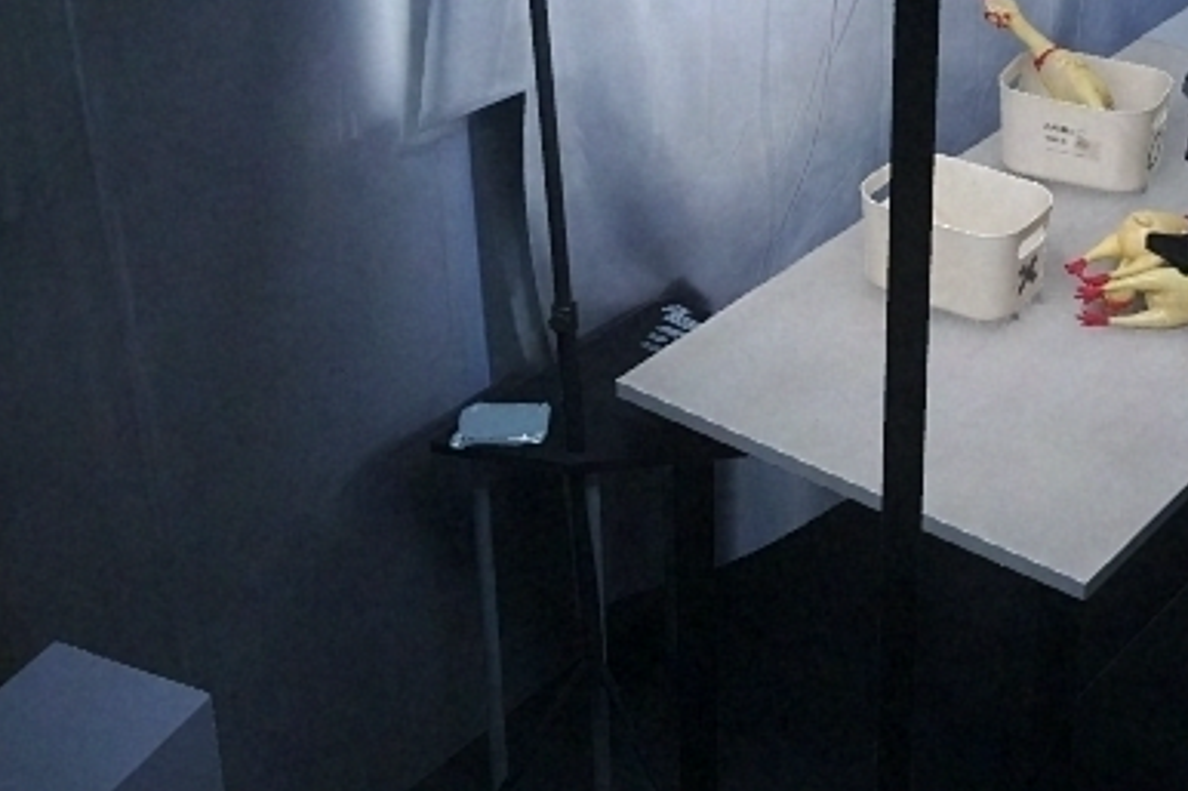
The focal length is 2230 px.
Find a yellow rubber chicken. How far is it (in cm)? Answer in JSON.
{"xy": [1069, 75], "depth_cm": 340.9}
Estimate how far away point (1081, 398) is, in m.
2.861
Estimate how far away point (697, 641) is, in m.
3.056
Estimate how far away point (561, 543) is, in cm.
341.4
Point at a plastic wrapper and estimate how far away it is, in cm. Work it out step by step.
Position in the image: (524, 426)
Endpoints: (459, 426), (547, 426)
Size in the image = 547 - 459 = 88 px
Real size ~ 11.7 cm
Depth = focal length * real size / size in the image = 2230 * 11.7 / 88 = 296.5 cm
